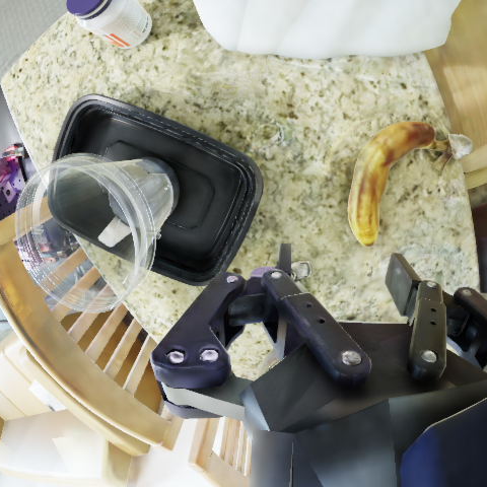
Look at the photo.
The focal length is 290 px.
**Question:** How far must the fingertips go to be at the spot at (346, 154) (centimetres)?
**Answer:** 17.2 cm.

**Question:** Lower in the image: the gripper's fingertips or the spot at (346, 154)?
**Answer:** The gripper's fingertips.

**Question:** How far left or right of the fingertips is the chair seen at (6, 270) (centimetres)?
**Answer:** 41.0 cm to the left.

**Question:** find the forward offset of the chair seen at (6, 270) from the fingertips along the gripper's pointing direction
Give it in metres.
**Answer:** 0.045 m.

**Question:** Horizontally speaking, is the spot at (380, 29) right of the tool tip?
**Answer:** Yes.

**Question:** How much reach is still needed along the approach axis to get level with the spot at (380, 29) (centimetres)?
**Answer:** 9.3 cm.

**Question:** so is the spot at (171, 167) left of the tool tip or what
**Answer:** Yes.

